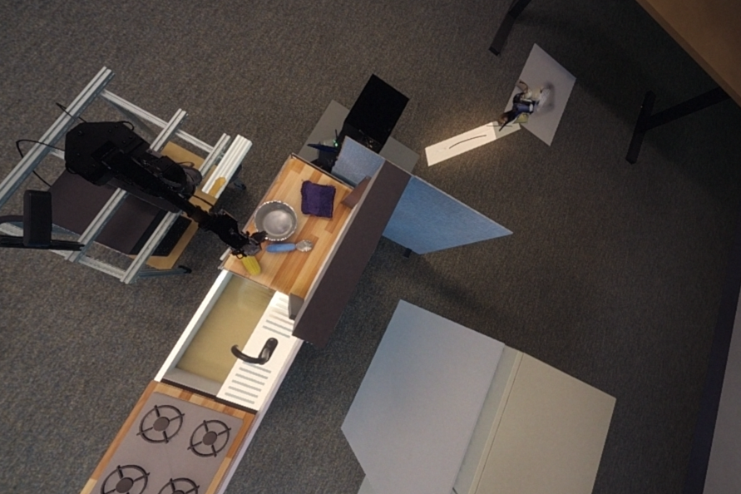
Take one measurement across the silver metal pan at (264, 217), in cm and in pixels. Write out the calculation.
True size: about 11.7 cm
Edges: (261, 205), (290, 235)
Size in pixels = sqrt((290 - 261)^2 + (235 - 205)^2) = 42 px
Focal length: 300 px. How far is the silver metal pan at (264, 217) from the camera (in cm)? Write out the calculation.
Distance = focal length * true size / size in pixels = 300 * 11.7 / 42 = 83.6 cm
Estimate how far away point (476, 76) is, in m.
1.856
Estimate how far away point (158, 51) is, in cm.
130.8
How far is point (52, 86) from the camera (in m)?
1.180
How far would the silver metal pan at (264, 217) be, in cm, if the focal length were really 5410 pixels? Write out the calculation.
Distance = focal length * true size / size in pixels = 5410 * 11.7 / 42 = 1507.1 cm
